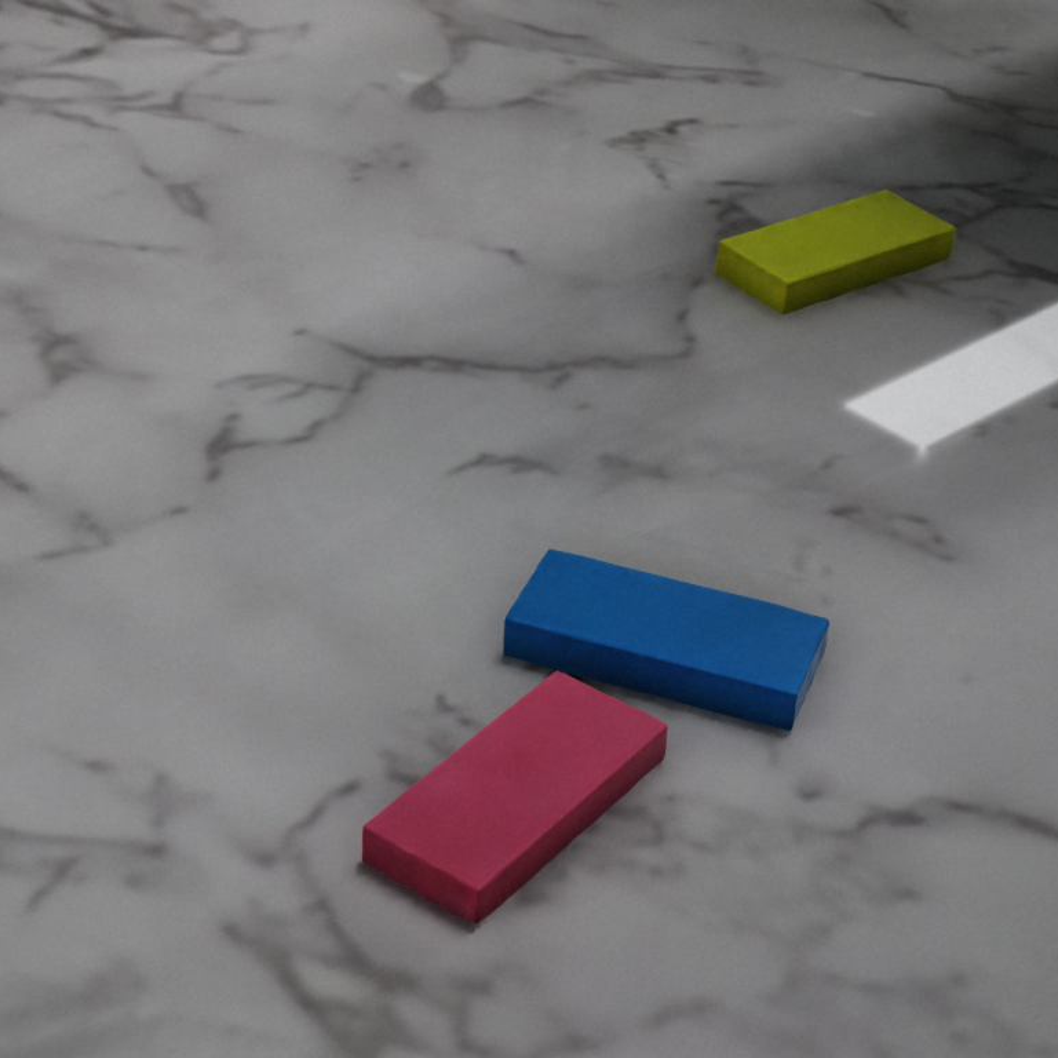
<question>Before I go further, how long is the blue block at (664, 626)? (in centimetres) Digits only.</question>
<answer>4.4</answer>
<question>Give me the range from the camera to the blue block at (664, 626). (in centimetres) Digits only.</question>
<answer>33.3</answer>
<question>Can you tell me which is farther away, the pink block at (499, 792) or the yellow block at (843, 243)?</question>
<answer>yellow block</answer>
